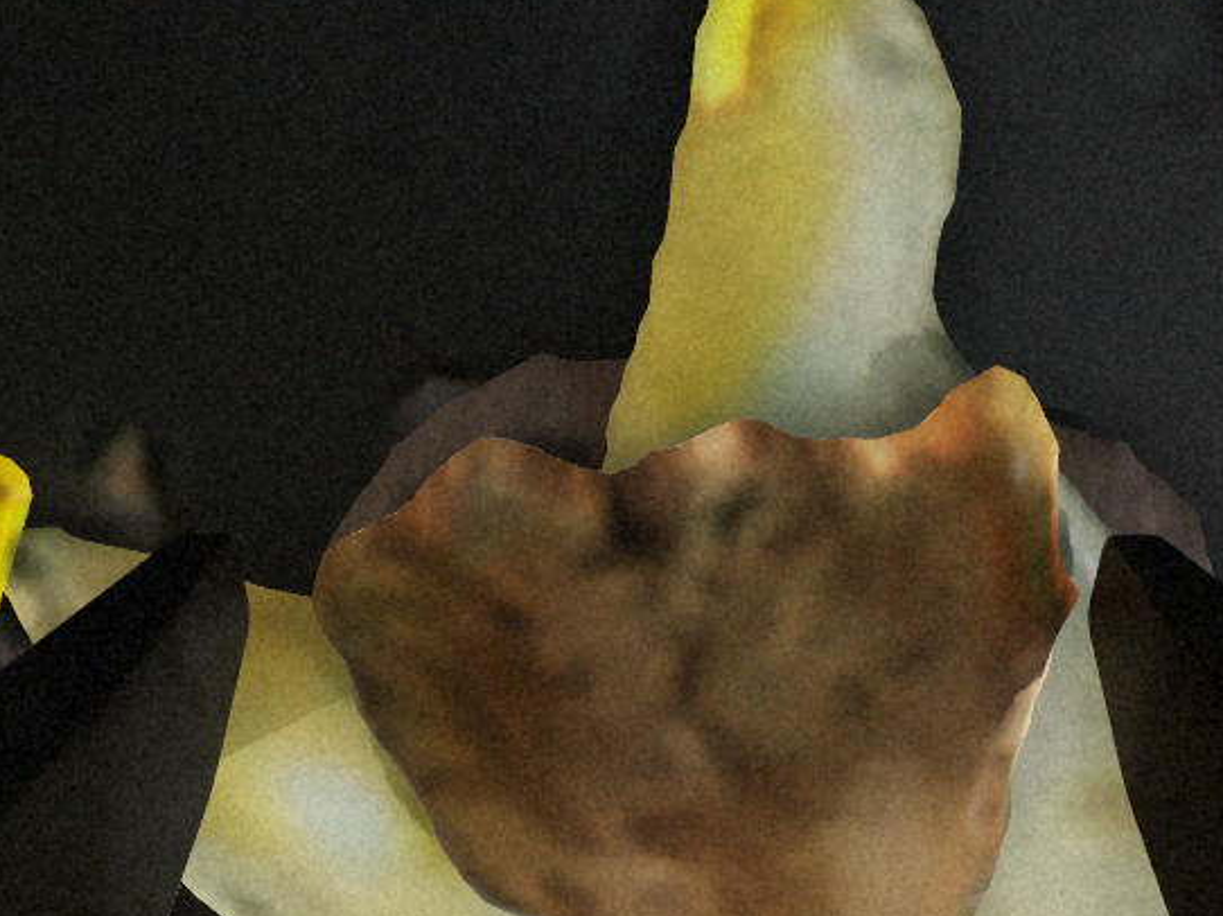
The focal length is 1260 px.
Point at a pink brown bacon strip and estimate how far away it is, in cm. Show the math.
Position in the image: (718, 714)
Edges: (392, 760), (1046, 671)
Size in the image = √((1046 - 392)² + (760 - 671)²) = 660 px
Physical size ≈ 5.8 cm
Depth = focal length × physical size / size in the image = 1260 × 5.8 / 660 = 11.1 cm
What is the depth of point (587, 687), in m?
0.109
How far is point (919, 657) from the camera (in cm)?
10.8
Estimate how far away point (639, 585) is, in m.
0.106
